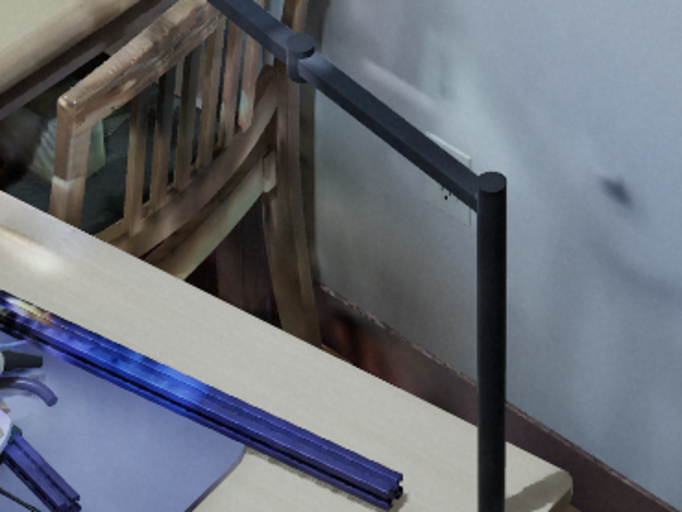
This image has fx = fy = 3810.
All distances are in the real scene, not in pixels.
what is distance between the spot at pixel column 219, row 302 and the spot at pixel column 481, row 126
Tell me briefly.
Answer: It's about 0.62 m.
Estimate how far from the lens the spot at pixel column 296, row 54 is. Tell me briefly.
Answer: Maybe 3.63 m.
Along the viewing direction, how far away is the spot at pixel column 119, row 437? Tell me briefly.
Answer: Maybe 3.88 m.
In this picture, how far from the camera is the spot at pixel column 87, row 124? Use a full sentence.
Answer: The camera is 4.15 m from the spot at pixel column 87, row 124.
How far is the spot at pixel column 481, row 126 from where the picture was taken? Tell me briefly.
Answer: Estimated at 4.53 m.
Distance between the spot at pixel column 401, row 305 and the spot at pixel column 87, row 124 please
Tell me briefly.
Answer: My estimate is 0.83 m.
How much is the distance from the spot at pixel column 93, row 365 to the spot at pixel column 119, row 437? Tell me briefly.
Answer: Straight line: 0.10 m.
